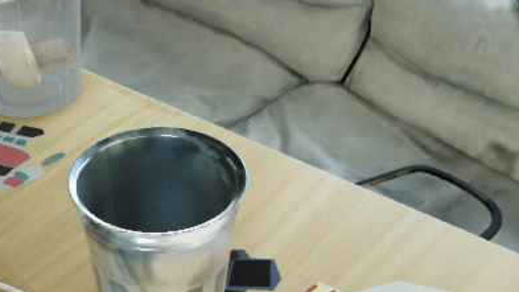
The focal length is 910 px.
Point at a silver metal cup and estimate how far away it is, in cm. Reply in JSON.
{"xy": [167, 184], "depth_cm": 51.8}
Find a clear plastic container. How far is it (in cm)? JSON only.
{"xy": [13, 16], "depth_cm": 66.3}
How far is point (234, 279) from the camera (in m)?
0.585
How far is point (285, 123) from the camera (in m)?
1.860
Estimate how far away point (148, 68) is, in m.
2.049
